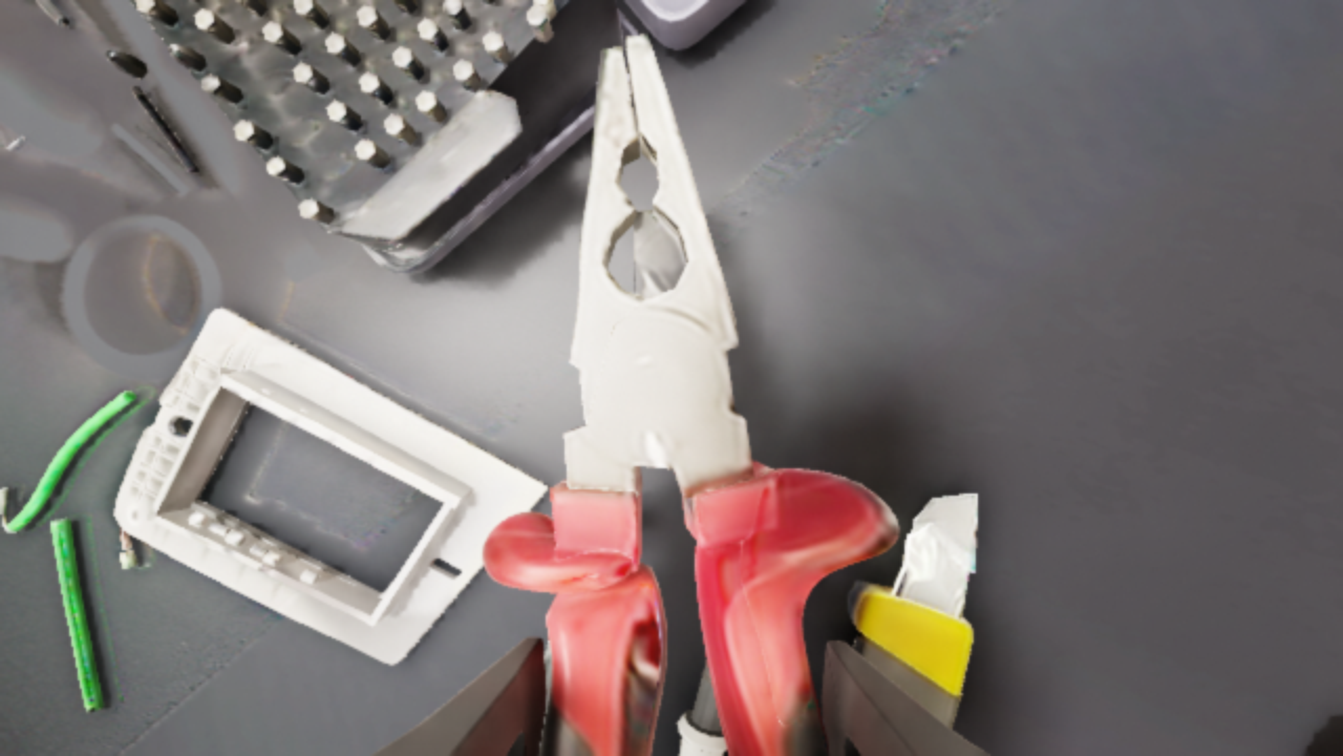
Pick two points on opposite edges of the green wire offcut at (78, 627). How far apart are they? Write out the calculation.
Physical size ≈ 5.6 cm
Edges: (59, 518), (93, 711)
Apparent size = √((93 − 59)² + (711 − 518)²) = 196 px
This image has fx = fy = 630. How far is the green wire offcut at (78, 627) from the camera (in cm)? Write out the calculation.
Depth = focal length × physical size / apparent size = 630 × 5.6 / 196 = 18.0 cm
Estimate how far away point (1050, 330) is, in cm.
17.7
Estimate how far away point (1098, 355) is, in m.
0.177
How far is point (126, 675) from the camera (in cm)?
18.3
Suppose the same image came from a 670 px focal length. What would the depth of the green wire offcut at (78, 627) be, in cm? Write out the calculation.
Depth = focal length × physical size / apparent size = 670 × 5.6 / 196 = 19.1 cm
